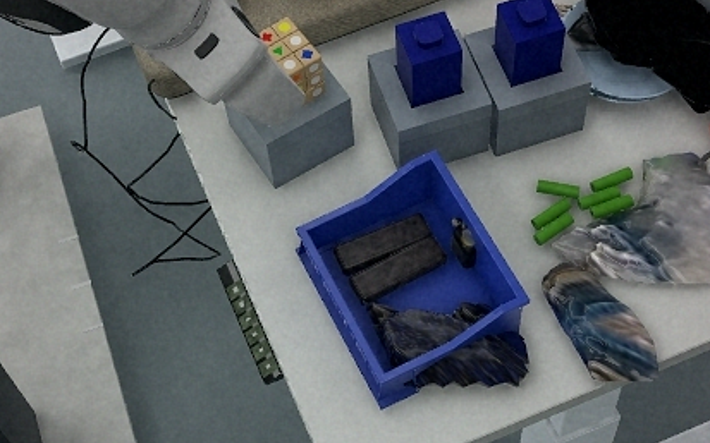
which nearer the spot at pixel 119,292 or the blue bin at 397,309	The blue bin at 397,309
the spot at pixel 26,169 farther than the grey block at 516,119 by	0.9 m
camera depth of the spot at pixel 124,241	2.1 m
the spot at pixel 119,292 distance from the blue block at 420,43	1.0 m
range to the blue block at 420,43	1.2 m
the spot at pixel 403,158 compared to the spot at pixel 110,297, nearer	The spot at pixel 403,158
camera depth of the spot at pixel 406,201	1.3 m
